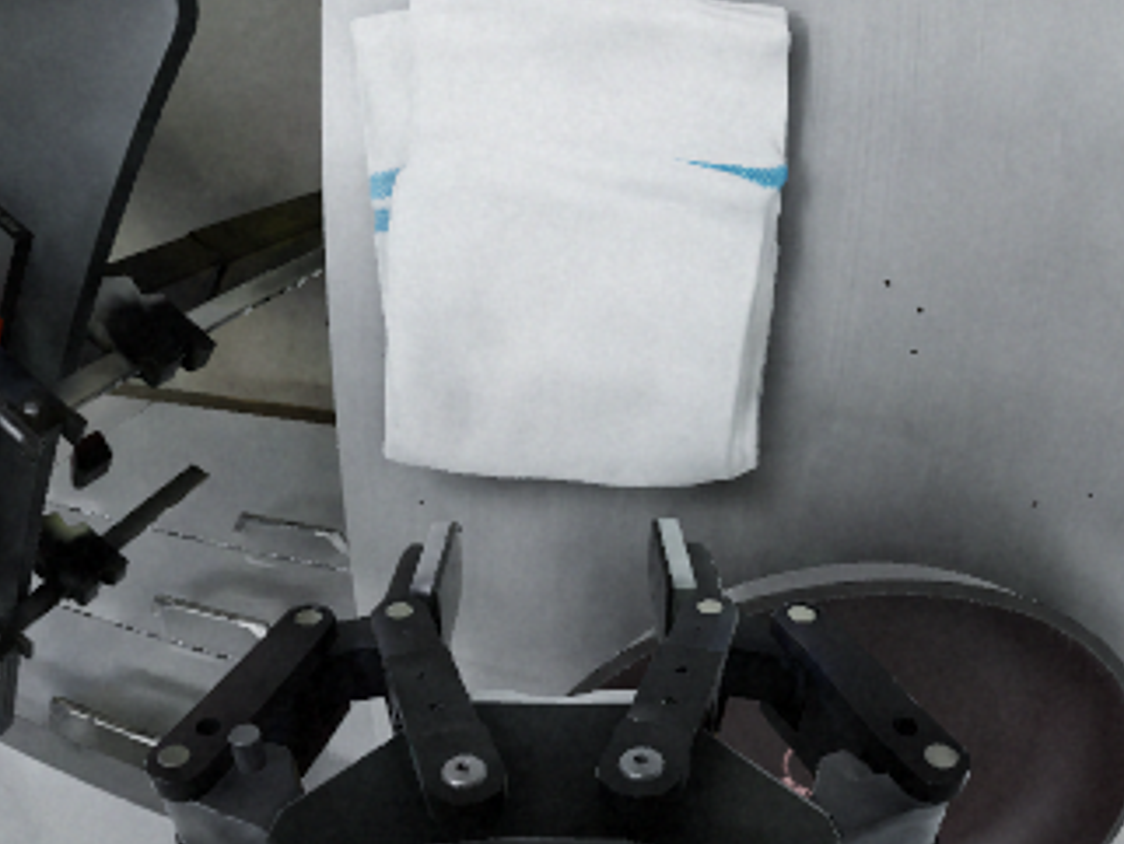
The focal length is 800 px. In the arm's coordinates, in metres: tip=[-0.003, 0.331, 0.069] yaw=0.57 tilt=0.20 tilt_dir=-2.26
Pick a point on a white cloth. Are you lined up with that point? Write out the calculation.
White cloth: pixel (572, 281)
Where the gripper would land: (607, 407)
Offset right in the image ≈ -0.014 m
Offset up in the image ≈ 0.045 m
Image right, in the arm's axes = (cos(yaw), sin(yaw)) = (cos(0.57), sin(0.57)) = (0.842, 0.540)
Image up, in the arm's axes = (-sin(yaw), cos(yaw)) = (-0.540, 0.842)
Move = offset right · image right + offset up · image up = -0.014 · (0.842, 0.540) + 0.045 · (-0.540, 0.842) = (-0.036, 0.030) m
Target = tip + move = (-0.003, 0.331) + (-0.036, 0.030) = (-0.039, 0.361) m
Length of the move = √((-0.036)² + 0.030²) = 0.047 m
Lined up (within 0.02 m)? 0.047 ≥ 0.02, so no
